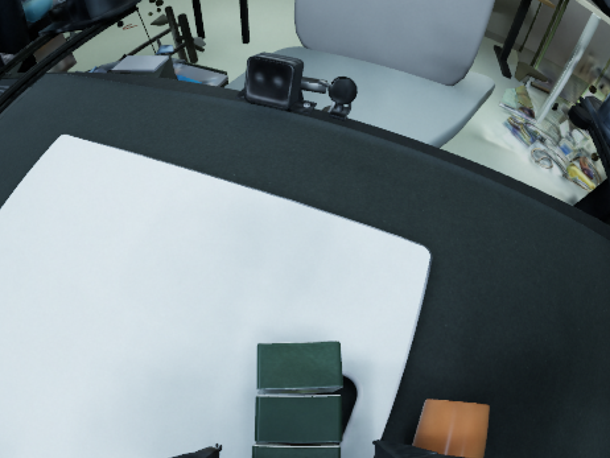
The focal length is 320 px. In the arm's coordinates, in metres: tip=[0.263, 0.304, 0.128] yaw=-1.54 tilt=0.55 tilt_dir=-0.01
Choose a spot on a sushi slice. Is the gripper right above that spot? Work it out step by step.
Sushi slice: at (316, 376)
Spot straight below the gripper: (296, 444)
Error right in the picture ≈ 0.007 m
Error up in the picture ≈ 0.032 m
Picture right, in the arm's axes = (cos(yaw), sin(yaw)) = (cos(-1.54), sin(-1.54)) = (0.031, -1.000)
Picture up, in the arm's axes = (-sin(yaw), cos(yaw)) = (1.000, 0.031)
Move = error right * picture right + error up * picture up = 0.007 * (0.031, -1.000) + 0.032 * (1.000, 0.031) = (0.032, -0.006) m
Goal = tip + move = (0.263, 0.304) + (0.032, -0.006) = (0.295, 0.298) m
Distance to move = sqrt(0.032^2 + (-0.006)^2) = 0.033 m
Lined up (within 0.02 m)? 0.033 >= 0.02, so no
